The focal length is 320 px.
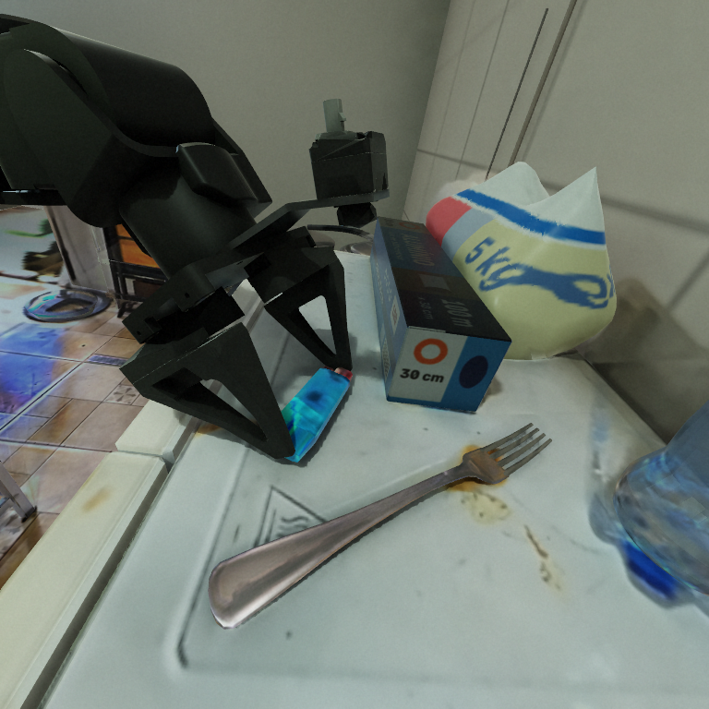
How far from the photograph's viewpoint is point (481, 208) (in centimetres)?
37.7

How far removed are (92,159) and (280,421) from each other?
0.136m

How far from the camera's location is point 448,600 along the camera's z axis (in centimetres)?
14.0

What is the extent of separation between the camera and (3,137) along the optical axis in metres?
0.154

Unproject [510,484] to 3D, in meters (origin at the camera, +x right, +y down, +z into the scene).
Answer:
(0.095, 0.079, 0.196)

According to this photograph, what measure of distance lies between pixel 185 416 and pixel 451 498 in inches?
6.41

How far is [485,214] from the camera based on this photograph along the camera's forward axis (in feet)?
1.201

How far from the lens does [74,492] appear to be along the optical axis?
4.315 ft

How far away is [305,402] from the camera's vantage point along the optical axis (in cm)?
20.0

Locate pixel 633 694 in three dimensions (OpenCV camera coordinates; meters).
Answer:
(0.109, 0.132, 0.124)

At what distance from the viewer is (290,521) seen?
157 millimetres

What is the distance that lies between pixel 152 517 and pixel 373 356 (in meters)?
0.190

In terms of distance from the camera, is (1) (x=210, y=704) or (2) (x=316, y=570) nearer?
(1) (x=210, y=704)

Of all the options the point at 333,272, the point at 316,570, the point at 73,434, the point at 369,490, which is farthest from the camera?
the point at 73,434

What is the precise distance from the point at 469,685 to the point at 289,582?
7.7cm

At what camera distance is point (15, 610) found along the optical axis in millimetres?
112

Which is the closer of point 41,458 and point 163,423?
point 163,423

